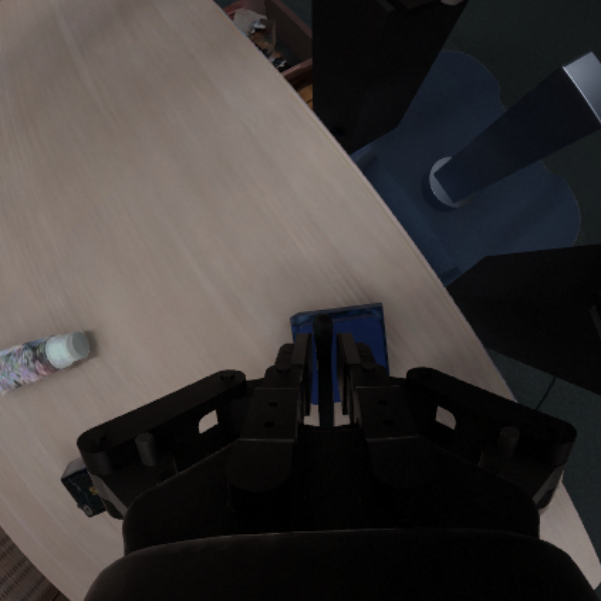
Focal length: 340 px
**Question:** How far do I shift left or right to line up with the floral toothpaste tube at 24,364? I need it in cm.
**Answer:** 29cm to the left

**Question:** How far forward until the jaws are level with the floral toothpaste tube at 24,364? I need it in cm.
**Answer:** 8cm

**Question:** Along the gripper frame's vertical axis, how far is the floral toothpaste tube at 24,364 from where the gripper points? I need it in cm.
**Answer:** 6cm down

